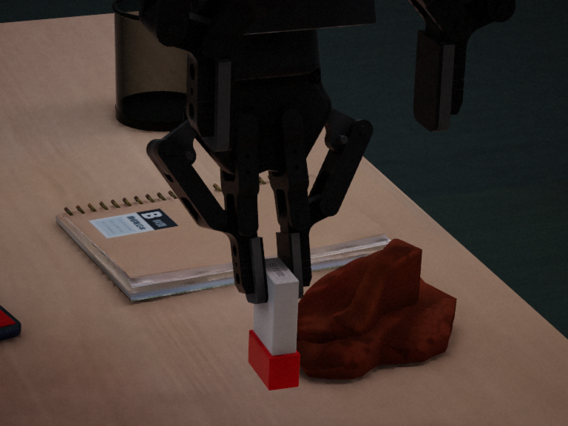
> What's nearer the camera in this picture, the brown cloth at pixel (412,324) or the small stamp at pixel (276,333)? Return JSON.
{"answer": "small stamp"}
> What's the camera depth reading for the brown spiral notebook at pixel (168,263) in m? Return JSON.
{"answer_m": 1.38}
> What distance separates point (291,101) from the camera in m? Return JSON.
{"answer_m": 1.11}
